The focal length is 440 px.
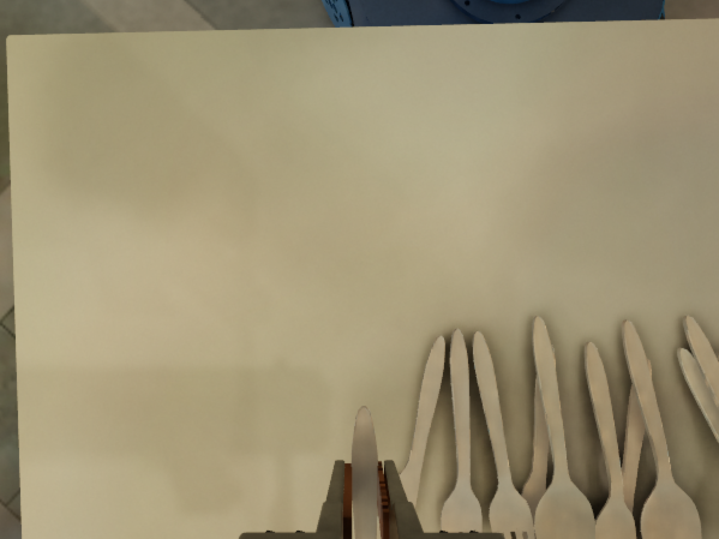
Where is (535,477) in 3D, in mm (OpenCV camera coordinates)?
(105, 124, 263)

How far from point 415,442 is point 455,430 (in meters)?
0.025

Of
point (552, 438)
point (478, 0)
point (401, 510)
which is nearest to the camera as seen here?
point (401, 510)

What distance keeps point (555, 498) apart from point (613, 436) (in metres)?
0.051

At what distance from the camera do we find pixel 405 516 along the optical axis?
0.133 m

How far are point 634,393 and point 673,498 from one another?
65mm

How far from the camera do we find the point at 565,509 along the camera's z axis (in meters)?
0.264

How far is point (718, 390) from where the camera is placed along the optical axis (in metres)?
0.254

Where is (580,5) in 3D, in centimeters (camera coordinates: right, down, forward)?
(36.9, -44.2, 74.0)

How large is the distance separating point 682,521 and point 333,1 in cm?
96.5

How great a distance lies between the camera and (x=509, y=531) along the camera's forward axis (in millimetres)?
263

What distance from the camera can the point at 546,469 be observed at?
263mm

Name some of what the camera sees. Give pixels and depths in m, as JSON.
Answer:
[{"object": "beige knife", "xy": [360, 463], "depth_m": 0.176}, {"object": "beige spoon", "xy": [553, 521], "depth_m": 0.265}, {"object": "beige fork", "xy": [615, 532], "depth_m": 0.263}]

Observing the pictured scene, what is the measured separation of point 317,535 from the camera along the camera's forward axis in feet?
0.371

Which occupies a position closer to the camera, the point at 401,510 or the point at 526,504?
the point at 401,510

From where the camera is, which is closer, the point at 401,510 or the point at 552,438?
the point at 401,510

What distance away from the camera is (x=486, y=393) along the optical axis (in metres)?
0.257

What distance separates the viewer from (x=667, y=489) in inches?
10.16
